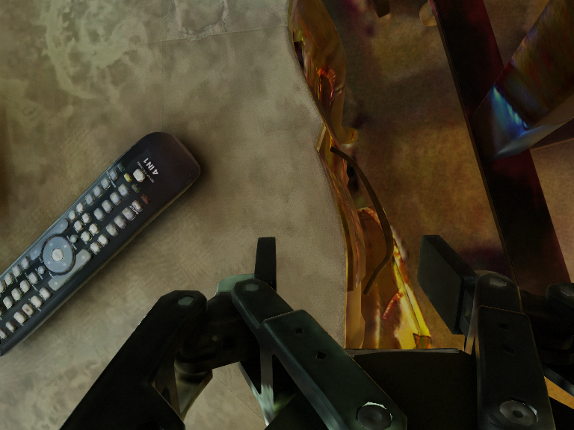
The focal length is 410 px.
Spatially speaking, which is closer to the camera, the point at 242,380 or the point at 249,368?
the point at 249,368

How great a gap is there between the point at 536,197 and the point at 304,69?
481 millimetres

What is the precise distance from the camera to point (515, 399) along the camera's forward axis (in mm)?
75

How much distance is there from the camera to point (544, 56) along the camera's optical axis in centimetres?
36.6

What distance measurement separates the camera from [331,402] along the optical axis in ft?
0.245

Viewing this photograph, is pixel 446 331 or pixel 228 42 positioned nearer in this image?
pixel 228 42

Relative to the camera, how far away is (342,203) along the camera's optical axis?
0.326 metres

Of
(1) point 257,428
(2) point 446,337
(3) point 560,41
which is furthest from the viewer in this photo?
(2) point 446,337

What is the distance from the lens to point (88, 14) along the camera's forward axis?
1.060 feet

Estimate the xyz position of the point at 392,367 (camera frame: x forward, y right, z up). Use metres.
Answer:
(0.093, 0.024, -0.034)

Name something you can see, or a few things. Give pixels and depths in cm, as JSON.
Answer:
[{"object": "black remote", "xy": [125, 193], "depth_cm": 27.6}]

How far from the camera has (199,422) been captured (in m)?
0.284

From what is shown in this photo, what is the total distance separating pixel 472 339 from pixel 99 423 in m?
0.088

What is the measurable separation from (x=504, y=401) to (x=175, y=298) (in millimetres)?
82

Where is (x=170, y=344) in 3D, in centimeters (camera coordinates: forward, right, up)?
(9.7, -2.8, -3.1)

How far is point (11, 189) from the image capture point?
0.334 m

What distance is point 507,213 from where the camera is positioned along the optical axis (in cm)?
63.9

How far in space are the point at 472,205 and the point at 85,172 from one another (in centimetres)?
68.6
